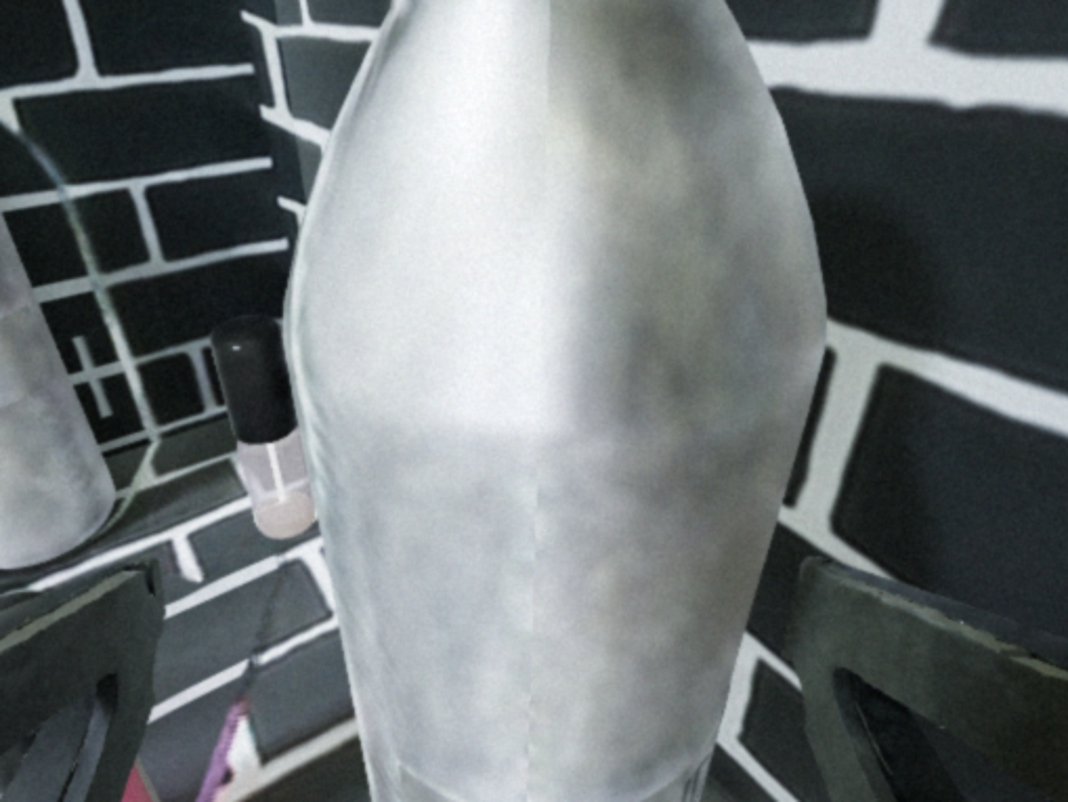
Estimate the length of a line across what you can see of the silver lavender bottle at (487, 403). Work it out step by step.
Physical size ≈ 5.2 cm
Edges: (300, 430), (822, 357)
Size in pixels = √((822 − 300)² + (430 − 357)²) = 527 px
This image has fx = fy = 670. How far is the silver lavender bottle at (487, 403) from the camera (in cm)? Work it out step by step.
Distance = focal length × physical size ÷ size in pixels = 670 × 5.2 ÷ 527 = 6.6 cm
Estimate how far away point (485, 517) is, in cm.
6.1
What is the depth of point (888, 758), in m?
0.071
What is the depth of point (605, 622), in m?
0.067
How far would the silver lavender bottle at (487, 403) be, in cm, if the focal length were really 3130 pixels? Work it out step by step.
Distance = focal length × physical size ÷ size in pixels = 3130 × 5.2 ÷ 527 = 30.9 cm
